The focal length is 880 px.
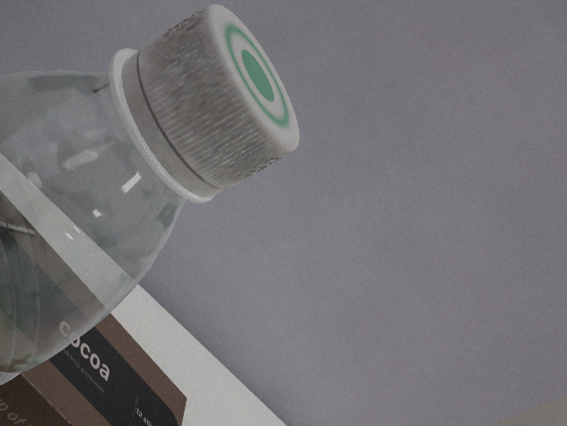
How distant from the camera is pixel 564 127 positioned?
0.417m

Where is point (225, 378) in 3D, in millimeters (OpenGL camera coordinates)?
(-33, -94, -495)

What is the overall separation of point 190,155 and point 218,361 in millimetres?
358

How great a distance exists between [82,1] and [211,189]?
0.236m

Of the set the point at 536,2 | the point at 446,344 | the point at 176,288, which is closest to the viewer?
the point at 536,2

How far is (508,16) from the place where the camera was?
0.383 metres

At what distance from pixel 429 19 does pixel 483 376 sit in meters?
0.236

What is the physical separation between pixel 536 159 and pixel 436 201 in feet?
0.169

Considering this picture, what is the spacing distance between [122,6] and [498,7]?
0.158m

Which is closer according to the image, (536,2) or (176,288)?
(536,2)

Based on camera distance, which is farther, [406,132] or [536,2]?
[406,132]

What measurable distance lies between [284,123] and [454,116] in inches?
10.35

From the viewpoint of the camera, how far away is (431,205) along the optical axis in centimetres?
44.3

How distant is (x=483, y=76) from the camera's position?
1.311 ft

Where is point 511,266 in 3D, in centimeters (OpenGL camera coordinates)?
(12.2, -2.9, -47.0)

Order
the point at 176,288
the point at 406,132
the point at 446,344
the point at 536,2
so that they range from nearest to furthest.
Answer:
the point at 536,2
the point at 406,132
the point at 176,288
the point at 446,344

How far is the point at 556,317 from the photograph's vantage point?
0.494 m

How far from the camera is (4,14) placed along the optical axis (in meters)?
0.374

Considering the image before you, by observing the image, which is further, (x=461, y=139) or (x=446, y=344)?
(x=446, y=344)

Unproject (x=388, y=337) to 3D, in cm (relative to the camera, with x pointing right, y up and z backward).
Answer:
(6.0, -7.1, -50.0)

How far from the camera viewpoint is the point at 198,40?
0.494 ft

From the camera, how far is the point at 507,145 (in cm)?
42.3

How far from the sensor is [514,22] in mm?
384
